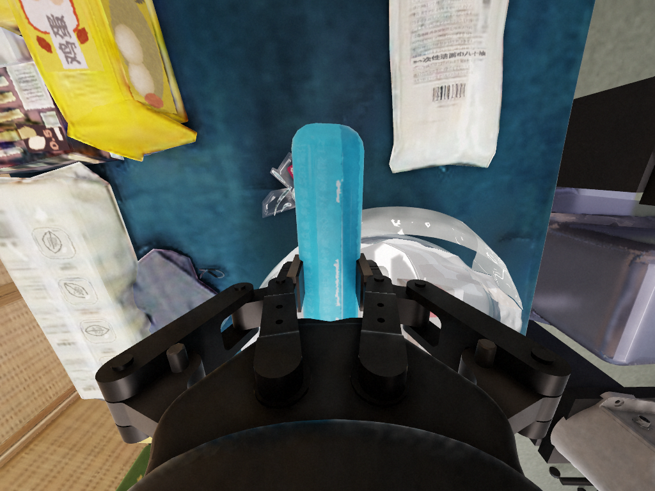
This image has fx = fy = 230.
how far between the yellow snack package located at 87,41 and the white packet located at 460,121
I need it in centimeters. Tell me briefly.

approx 36.3 cm

Check which of the white packet located at 460,121 and the yellow snack package located at 87,41 is farther from the camera. Answer in a sentence.

I think the white packet.

Distance of point 320,2 from camera < 10 cm? Answer yes or no.

no

Please compute the straight-line distance between point 412,179 and point 639,394. I need it in centimeters. Answer in a sentence.

They're about 56.4 cm apart.

Who's farther from the camera here, point 431,174 or point 410,360? Tell me briefly.

Probably point 431,174.

If you stretched a string from point 410,360 straight to point 202,270, how long would it be in centimeters? Tell me briefly.

Somewhere around 33.8 cm.

closer one? point 44,446 / point 412,179
Answer in a sentence.

Point 412,179 is closest.

